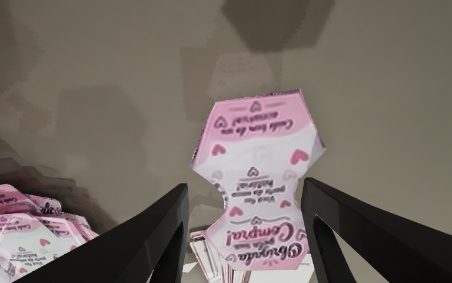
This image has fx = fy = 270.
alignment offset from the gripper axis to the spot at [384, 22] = Right by 6.5 cm / up by 6.0 cm
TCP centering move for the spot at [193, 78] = Left by 2.3 cm / up by 3.4 cm
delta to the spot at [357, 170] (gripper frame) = Right by 7.1 cm / down by 2.1 cm / forward by 4.8 cm
